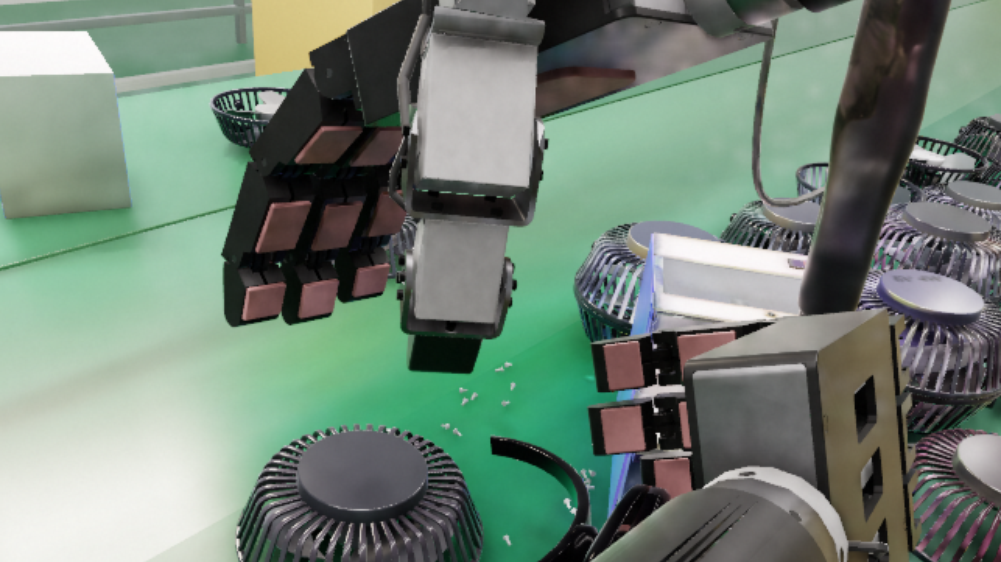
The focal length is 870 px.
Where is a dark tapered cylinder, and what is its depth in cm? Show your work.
Pixel: (878, 75)
Endpoints: (831, 139), (908, 158)
Size in the image = sqrt((908 - 831)^2 + (158 - 139)^2) = 79 px
Physical size: about 3.6 cm
Distance = focal length * physical size / size in the image = 870 * 3.6 / 79 = 39.6 cm
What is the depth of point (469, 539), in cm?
49.9
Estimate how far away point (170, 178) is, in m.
0.964
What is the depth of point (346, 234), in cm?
46.9
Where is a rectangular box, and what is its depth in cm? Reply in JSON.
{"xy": [56, 154], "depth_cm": 82.6}
